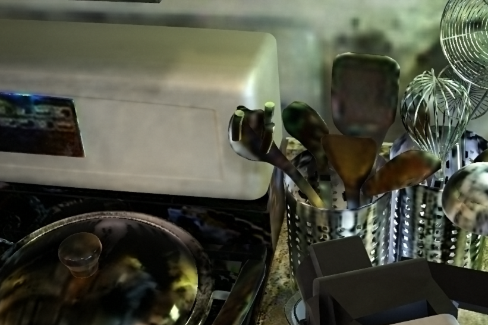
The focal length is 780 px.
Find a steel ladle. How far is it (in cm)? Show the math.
Location: (487, 190)
Edge pixels: (486, 162), (486, 235)
Size in the image = 235 - 162 = 73 px
Physical size ≈ 7.5 cm
Distance = focal length × physical size / size in the image = 780 × 7.5 / 73 = 80.1 cm
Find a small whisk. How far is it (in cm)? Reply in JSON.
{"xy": [439, 177], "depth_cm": 88.4}
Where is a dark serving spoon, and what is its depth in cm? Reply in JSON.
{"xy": [299, 113], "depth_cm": 84.7}
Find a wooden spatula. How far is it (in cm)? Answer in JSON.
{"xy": [350, 158], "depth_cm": 85.1}
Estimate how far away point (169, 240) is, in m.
0.91
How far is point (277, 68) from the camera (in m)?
0.98
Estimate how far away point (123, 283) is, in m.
0.84
